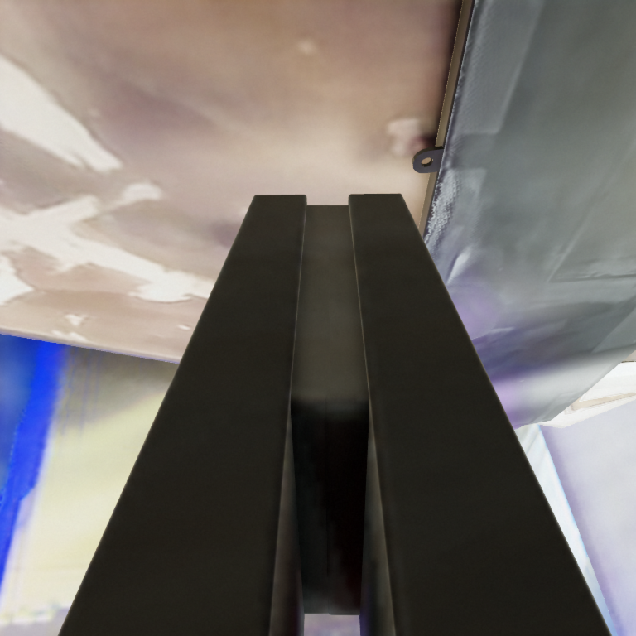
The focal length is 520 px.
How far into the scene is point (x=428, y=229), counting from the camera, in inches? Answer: Looks like 5in.
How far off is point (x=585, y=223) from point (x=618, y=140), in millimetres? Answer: About 29mm.
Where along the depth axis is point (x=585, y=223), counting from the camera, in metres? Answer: Looks like 0.14m.
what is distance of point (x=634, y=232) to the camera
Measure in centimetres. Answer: Around 15cm.
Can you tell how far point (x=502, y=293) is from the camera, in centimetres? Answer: Maybe 16cm.
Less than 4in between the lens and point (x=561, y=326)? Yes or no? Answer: No.
